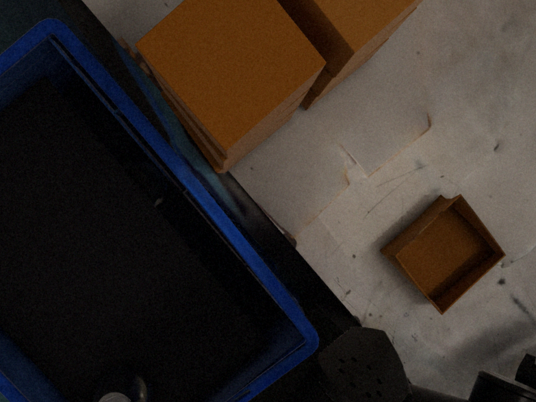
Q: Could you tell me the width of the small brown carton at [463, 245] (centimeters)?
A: It measures about 14.3 cm.
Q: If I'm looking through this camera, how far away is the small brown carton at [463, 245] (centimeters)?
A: 80.8 cm.
